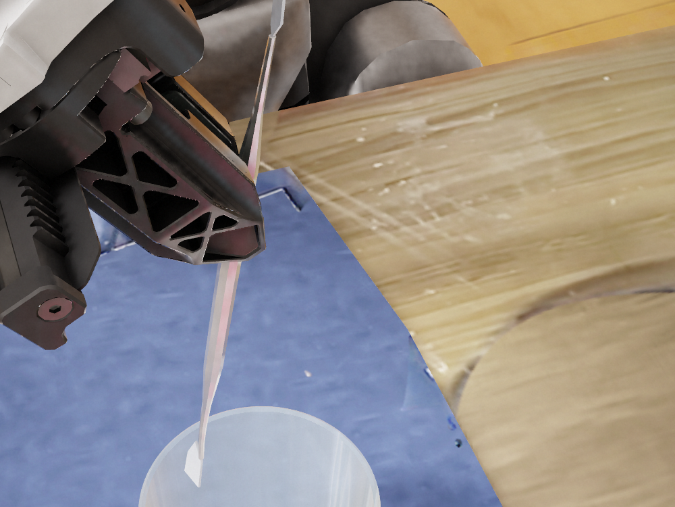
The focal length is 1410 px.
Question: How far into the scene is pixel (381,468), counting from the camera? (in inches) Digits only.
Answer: 20.4

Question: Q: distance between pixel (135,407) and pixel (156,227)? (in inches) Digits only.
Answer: 9.7

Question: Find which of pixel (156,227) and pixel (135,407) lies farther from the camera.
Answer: pixel (135,407)

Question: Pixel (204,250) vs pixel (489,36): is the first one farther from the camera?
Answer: no

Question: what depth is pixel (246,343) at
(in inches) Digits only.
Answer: 21.9

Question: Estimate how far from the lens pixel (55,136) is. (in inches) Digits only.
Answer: 10.0

